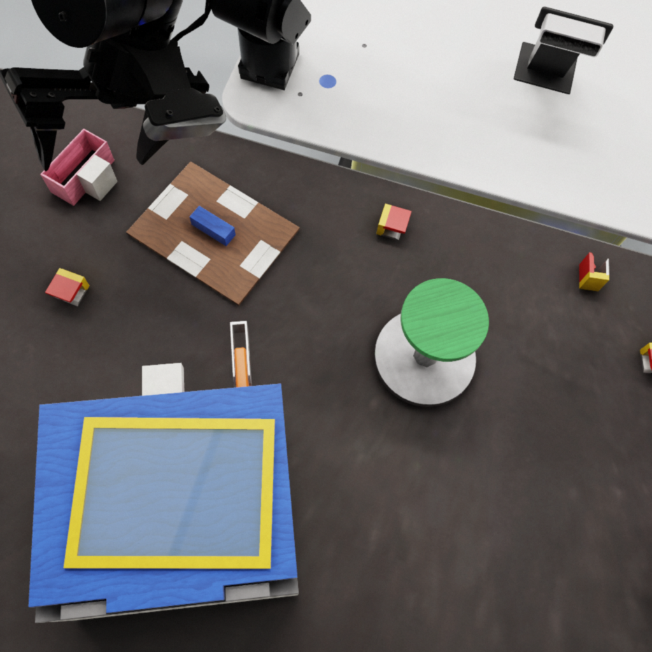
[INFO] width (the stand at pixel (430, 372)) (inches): 3.6
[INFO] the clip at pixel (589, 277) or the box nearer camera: box
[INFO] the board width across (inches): 5.5
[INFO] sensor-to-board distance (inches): 26.9
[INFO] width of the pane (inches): 5.5
